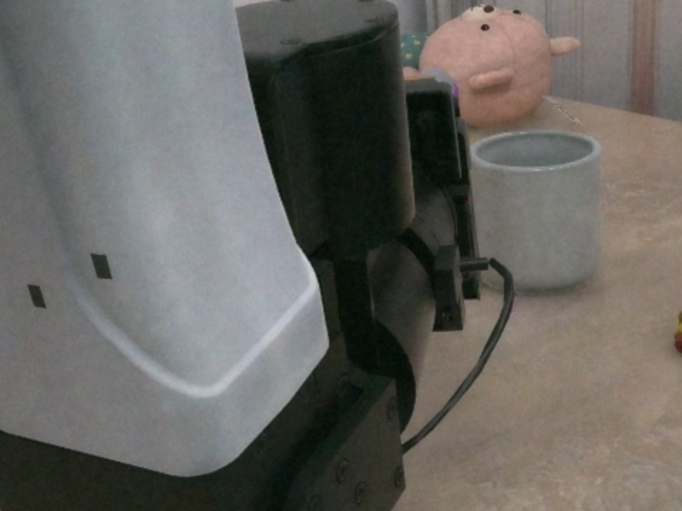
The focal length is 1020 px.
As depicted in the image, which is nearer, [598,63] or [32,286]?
[32,286]

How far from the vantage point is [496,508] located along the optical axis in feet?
1.283

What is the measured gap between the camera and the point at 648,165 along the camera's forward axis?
0.740 m

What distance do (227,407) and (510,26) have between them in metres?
0.699

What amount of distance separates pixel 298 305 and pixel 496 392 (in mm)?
267

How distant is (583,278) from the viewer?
21.92 inches

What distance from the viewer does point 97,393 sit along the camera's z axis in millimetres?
201

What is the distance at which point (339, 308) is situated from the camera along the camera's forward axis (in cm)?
27.2

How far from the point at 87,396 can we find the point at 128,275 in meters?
0.033

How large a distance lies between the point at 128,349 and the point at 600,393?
0.314 m

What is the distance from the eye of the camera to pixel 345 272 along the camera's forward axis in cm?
26.7

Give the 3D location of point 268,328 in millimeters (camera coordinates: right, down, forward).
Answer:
(-15, 15, 212)

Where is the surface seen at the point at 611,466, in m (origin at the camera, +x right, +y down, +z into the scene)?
(0.109, 0.085, 0.409)

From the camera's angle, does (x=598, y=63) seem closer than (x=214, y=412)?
No

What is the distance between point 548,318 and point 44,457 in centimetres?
35.7

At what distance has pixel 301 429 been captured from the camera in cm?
22.9

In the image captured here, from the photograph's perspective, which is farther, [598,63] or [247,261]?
[598,63]

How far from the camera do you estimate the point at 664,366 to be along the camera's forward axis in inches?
18.77

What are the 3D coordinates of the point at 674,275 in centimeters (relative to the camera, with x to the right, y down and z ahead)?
(18.6, 1.1, 56.7)

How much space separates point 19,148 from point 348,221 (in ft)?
0.341

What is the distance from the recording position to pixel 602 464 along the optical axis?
41.1 centimetres
